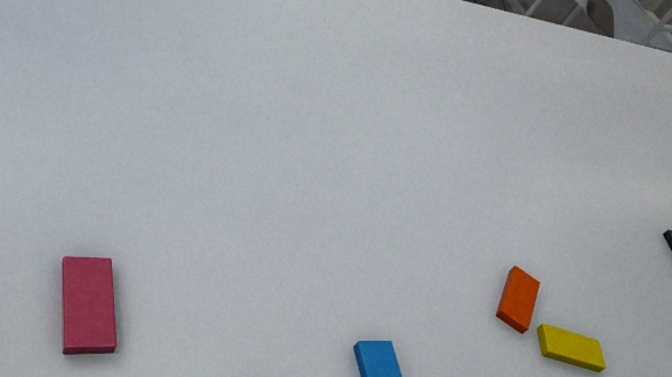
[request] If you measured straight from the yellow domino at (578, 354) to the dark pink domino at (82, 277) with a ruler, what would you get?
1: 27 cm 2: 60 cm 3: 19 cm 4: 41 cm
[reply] 1
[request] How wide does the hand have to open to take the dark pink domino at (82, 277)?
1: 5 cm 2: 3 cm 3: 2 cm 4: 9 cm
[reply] 3
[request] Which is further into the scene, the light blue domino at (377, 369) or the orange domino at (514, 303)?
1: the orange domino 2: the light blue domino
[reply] 1
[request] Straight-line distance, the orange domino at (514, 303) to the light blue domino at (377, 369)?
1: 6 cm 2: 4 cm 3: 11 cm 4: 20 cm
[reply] 3
